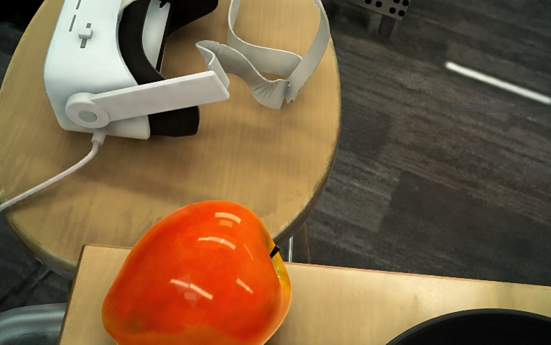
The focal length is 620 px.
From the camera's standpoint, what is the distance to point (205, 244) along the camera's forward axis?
0.267 meters

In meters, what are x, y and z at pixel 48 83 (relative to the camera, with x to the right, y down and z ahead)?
(-0.168, -0.066, 0.459)

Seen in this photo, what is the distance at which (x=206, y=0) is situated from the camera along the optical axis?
0.569 metres

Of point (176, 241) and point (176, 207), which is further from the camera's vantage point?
point (176, 207)

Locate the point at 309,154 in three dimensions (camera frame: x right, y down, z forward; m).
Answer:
(0.029, -0.015, 0.527)

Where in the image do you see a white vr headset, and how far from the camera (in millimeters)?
(116, 42), 468 millimeters

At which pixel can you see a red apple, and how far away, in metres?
(191,256), 0.265 metres

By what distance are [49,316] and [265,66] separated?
0.978 ft

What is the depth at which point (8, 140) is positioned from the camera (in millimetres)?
514

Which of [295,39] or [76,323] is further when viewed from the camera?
[295,39]

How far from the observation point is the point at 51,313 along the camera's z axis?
1.140 ft

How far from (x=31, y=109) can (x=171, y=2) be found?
15.4 centimetres

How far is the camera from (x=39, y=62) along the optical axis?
56.8cm

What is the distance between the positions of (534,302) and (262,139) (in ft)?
0.864

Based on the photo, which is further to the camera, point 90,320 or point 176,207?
point 176,207

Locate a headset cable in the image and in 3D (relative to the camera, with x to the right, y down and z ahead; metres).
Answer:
(95, 140), at (-0.140, -0.025, 0.481)

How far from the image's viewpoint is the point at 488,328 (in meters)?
0.283

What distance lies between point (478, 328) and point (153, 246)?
15.2 cm

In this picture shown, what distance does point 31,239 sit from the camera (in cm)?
44.6

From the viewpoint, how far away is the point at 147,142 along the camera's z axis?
0.523m
